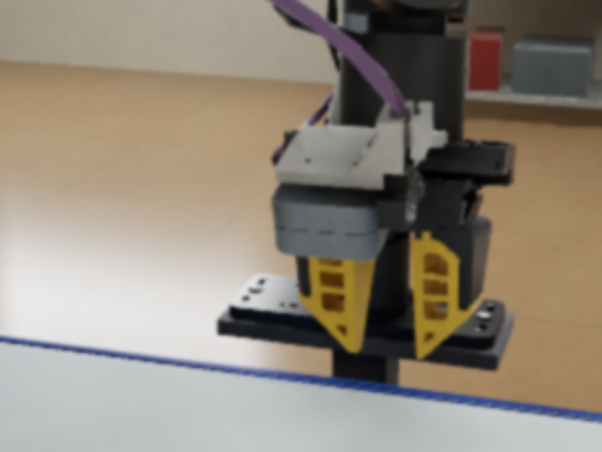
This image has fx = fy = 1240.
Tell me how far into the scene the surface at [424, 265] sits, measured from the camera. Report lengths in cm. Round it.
53 centimetres, roughly.
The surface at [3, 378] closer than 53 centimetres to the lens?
no
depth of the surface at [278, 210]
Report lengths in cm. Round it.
Around 47 centimetres.
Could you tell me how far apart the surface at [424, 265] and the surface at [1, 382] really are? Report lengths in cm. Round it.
Around 42 centimetres.
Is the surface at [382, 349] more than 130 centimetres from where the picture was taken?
no
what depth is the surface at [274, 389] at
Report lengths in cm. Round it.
I'd say 84 centimetres.
